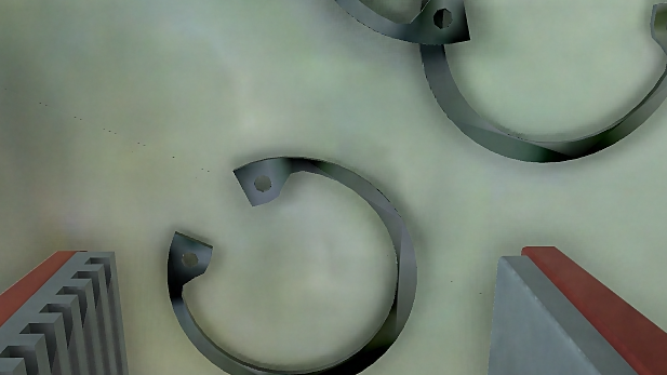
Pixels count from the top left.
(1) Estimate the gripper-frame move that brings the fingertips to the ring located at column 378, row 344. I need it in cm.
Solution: right 1.0, down 1.1, forward 1.8
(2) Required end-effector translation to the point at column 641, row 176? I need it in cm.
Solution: right 4.6, up 1.3, forward 1.9
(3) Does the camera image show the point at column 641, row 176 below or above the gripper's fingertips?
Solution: above
